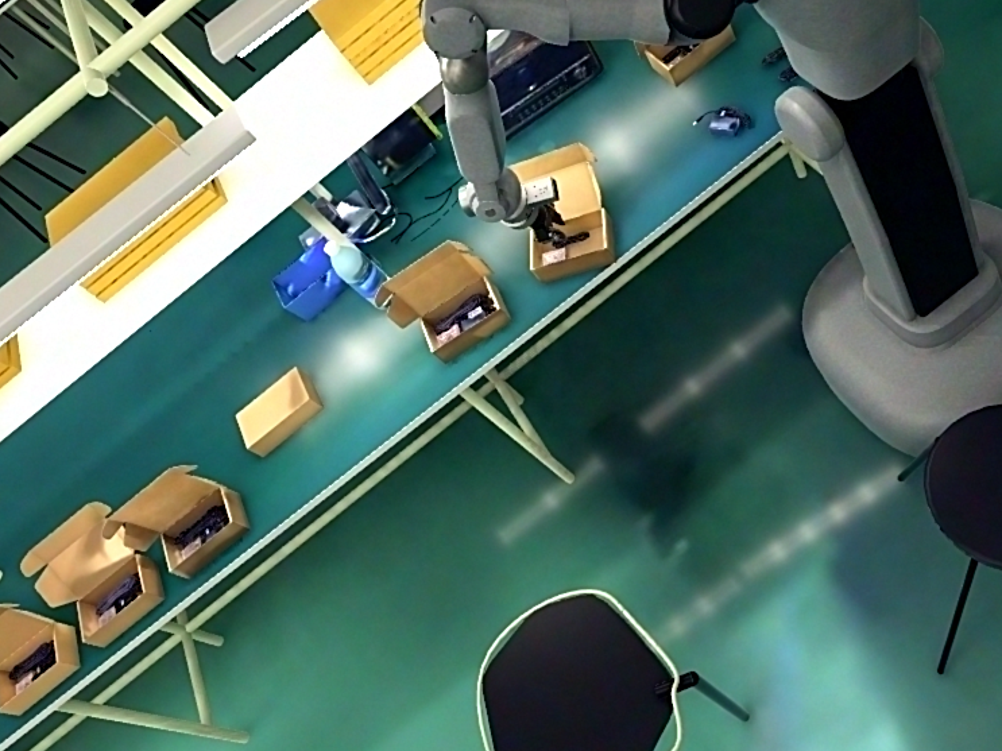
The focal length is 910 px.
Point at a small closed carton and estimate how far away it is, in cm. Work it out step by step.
Pixel: (302, 399)
Opposite edges: (244, 440), (313, 384)
Size in pixels = √((313 − 244)² + (440 − 384)²) = 89 px
True size ≈ 18.5 cm
Distance from the camera = focal length × true size ÷ size in pixels = 910 × 18.5 ÷ 89 = 189.2 cm
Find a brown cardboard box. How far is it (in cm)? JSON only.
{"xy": [23, 633], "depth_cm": 189.4}
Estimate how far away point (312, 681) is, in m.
2.505
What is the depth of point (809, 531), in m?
2.132
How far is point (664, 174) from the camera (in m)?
1.878
